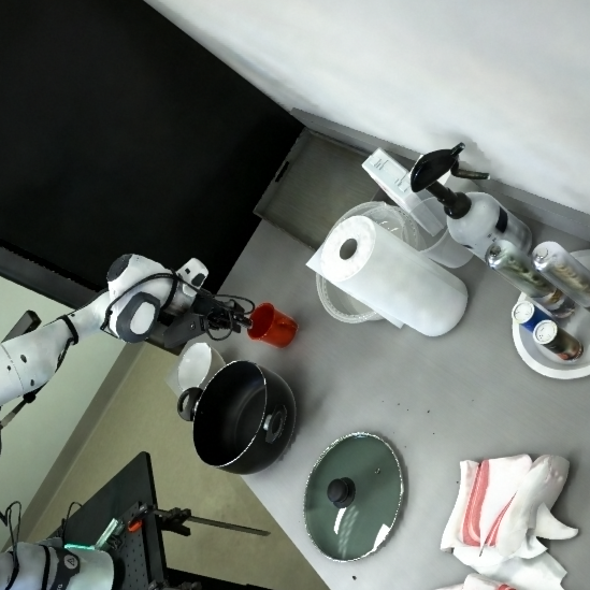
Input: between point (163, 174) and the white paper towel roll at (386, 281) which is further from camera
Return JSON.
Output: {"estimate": "point (163, 174)"}
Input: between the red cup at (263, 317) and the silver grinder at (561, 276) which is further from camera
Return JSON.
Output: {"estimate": "red cup"}
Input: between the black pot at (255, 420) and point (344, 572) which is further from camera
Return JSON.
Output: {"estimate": "black pot at (255, 420)"}
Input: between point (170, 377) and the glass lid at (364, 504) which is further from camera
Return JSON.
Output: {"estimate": "point (170, 377)"}
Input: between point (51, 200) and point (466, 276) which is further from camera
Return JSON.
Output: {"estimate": "point (51, 200)"}
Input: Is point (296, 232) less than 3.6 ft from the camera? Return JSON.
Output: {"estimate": false}
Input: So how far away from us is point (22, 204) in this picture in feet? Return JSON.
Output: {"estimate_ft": 6.1}
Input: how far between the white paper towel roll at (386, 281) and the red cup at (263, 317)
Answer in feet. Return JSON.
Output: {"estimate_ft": 1.8}
